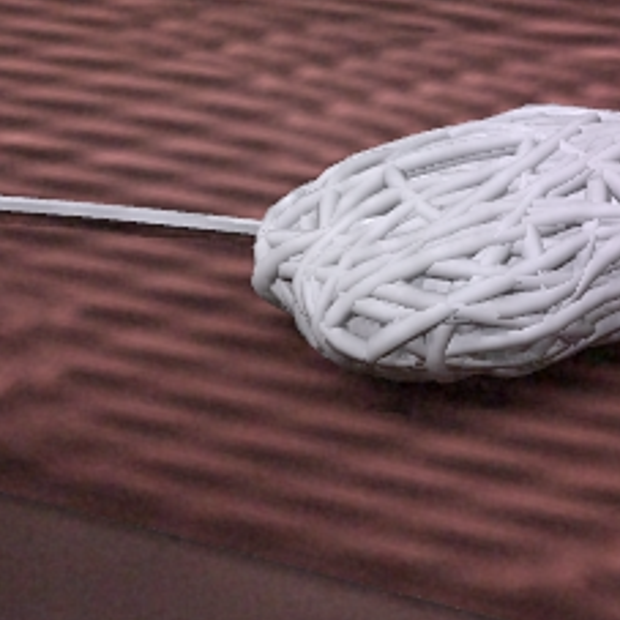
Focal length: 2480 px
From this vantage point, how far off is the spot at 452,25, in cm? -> 32.9
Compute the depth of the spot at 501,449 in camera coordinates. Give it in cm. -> 24.8
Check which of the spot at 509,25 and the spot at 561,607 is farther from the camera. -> spot at 509,25
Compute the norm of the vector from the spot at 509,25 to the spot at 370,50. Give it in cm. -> 1.9
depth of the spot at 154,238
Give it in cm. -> 28.8
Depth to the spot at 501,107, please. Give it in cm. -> 30.8
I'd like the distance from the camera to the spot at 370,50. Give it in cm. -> 32.4
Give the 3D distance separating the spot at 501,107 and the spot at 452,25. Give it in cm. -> 2.4
